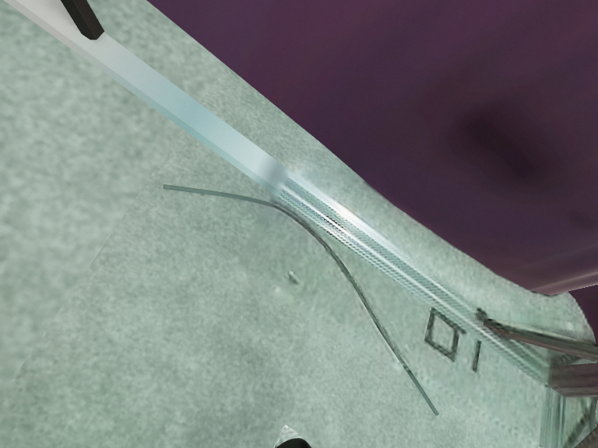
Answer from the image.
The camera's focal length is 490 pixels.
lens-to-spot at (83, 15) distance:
115.9 centimeters
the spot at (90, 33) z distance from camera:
119.2 centimeters
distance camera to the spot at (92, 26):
118.7 centimeters
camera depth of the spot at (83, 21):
116.8 centimeters
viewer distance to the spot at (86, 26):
117.7 centimeters
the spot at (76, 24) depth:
118.4 centimeters
